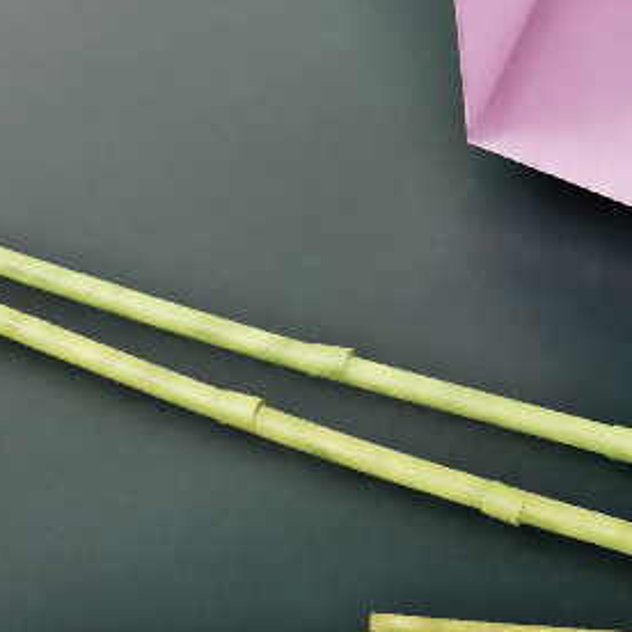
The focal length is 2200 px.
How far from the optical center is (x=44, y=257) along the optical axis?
48.8 centimetres

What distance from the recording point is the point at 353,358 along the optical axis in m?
0.47

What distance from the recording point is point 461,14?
0.46 meters

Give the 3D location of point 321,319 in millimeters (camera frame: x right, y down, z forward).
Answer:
(1, 1, 478)

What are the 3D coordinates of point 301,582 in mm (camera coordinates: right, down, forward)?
(-3, 53, 442)

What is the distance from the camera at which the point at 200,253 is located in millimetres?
488

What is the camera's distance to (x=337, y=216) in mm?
493

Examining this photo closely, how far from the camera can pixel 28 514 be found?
0.45 meters

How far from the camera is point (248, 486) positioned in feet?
1.49

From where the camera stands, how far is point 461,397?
1.503ft

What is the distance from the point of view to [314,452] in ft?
1.48
